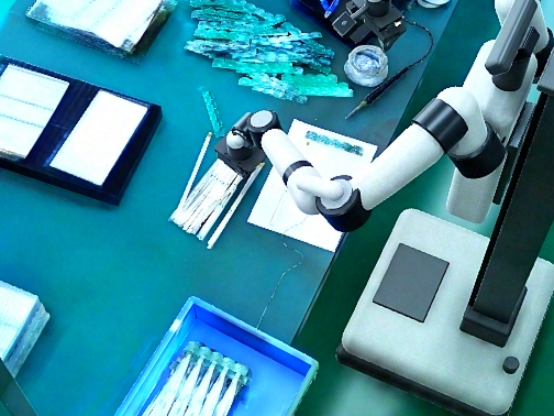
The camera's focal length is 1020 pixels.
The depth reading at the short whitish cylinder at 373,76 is 2.41m.
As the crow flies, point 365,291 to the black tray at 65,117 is 0.95m.
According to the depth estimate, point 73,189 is 2.25m from the camera.
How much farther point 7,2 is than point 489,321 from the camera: 0.94m.
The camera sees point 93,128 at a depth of 2.29m.
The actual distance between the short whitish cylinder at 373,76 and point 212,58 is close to 0.39m.
